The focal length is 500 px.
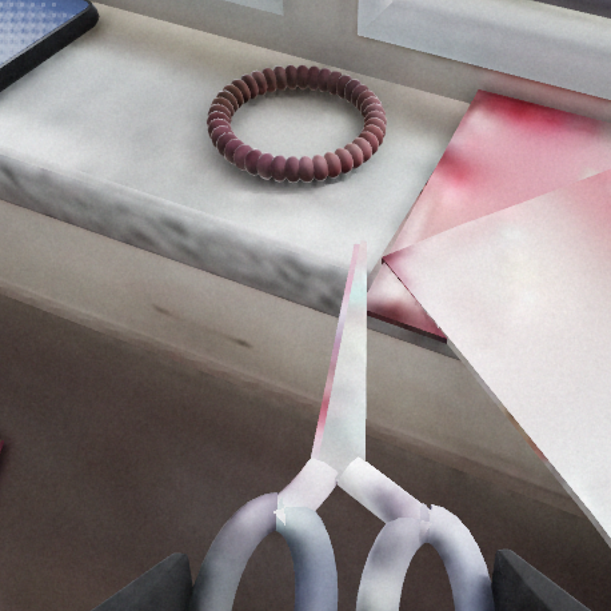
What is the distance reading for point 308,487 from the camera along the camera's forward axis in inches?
4.37

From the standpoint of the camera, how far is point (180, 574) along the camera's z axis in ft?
0.31

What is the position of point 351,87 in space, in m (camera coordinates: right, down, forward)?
(0.025, -0.104, 0.264)

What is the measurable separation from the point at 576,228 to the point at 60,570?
0.33m

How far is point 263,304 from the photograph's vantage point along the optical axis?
29.7cm

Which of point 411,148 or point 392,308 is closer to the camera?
point 392,308

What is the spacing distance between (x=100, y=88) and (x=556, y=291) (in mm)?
243

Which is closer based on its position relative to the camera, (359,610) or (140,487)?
(359,610)

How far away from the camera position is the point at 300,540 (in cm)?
10.4

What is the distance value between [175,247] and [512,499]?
0.25 meters

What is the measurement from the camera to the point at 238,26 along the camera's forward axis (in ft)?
1.01

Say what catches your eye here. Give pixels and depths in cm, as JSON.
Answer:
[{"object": "brown bead bracelet", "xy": [235, 96], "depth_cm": 26.4}, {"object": "scissors", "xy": [375, 608], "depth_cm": 9.3}, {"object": "flyer sheets", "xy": [504, 131], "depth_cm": 23.9}, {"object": "blue phone", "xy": [4, 42], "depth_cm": 29.8}]

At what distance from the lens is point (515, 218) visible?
0.20 metres

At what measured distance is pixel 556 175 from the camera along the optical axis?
8.62 inches

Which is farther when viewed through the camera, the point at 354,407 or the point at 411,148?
the point at 411,148

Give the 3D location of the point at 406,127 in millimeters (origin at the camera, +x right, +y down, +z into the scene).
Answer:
(51, -86, 259)

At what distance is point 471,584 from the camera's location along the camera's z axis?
0.09 m

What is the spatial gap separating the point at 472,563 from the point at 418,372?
18.1cm
